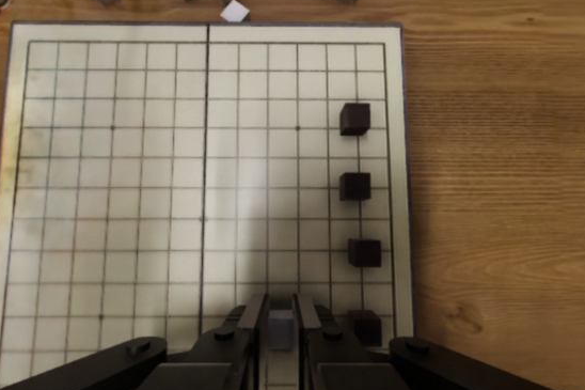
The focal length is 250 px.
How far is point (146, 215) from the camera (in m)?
0.112
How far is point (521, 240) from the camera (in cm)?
12.9
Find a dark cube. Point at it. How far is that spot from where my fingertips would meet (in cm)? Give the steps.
Where the fingertips would meet: pixel (280, 325), depth ≈ 9.8 cm
Dark cube: pixel (368, 254), depth ≈ 10.1 cm
Ahead = object depth − fingertip depth = 10.1 − 9.8 = 0.3 cm
Right of the fingertips ≈ 3.5 cm
Down from the fingertips ≈ -2.7 cm
Distance = √(ahead² + right² + down²) = √(0.3² + 3.5² + (-2.7)²) = 4.4 cm
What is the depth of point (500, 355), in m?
0.124
